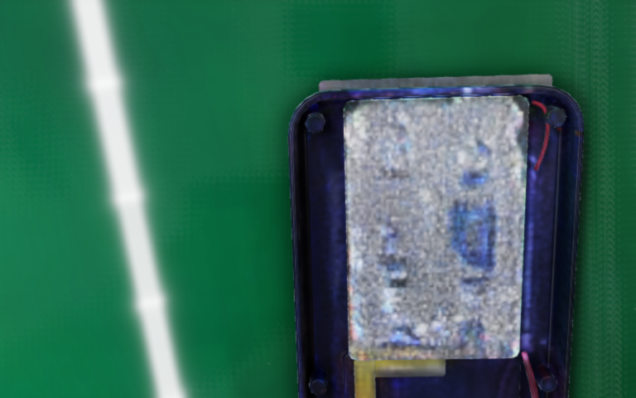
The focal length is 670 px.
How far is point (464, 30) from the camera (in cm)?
13.0
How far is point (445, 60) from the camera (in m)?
0.131
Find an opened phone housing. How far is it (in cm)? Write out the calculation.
Position in the image: (419, 246)
Edge pixels: (291, 235), (577, 235)
Apparent size = 577 - 291 = 286 px
Physical size: about 5.6 cm
Depth = focal length * physical size / apparent size = 670 * 5.6 / 286 = 13.1 cm
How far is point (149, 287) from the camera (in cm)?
14.4
